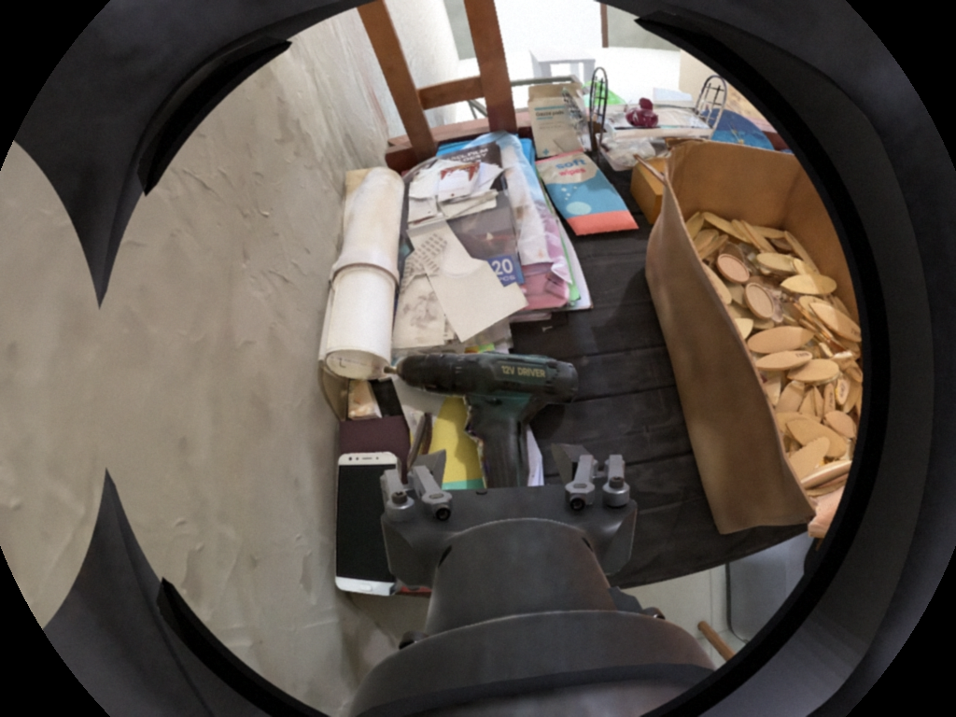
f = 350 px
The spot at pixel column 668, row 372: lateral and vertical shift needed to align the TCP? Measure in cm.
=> Right 21 centimeters and up 4 centimeters.
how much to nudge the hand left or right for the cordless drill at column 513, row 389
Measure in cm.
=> Right 2 centimeters.
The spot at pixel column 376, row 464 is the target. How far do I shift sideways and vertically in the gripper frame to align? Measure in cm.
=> Left 12 centimeters and down 6 centimeters.
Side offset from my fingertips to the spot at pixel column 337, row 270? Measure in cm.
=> Left 19 centimeters.
